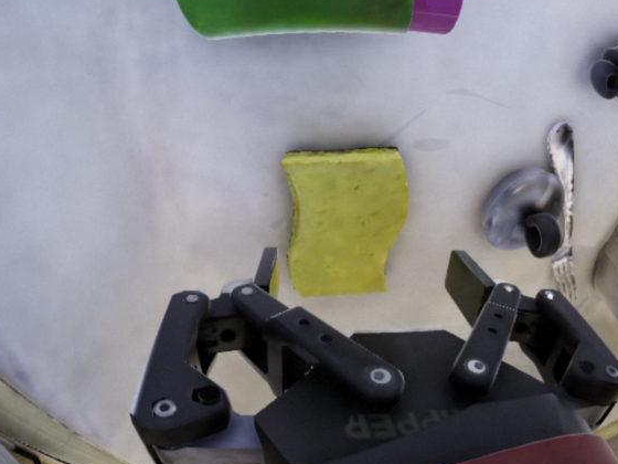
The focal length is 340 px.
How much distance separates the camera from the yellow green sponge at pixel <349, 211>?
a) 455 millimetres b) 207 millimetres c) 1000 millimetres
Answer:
b
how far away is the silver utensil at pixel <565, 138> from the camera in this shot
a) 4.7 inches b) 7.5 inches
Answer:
b
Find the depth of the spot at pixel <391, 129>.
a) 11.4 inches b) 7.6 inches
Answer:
b
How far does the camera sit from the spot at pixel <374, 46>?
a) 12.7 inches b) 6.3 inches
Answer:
b
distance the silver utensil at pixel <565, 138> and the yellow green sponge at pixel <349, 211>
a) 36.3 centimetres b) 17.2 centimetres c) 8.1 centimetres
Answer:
b
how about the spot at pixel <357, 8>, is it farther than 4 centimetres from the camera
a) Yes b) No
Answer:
a
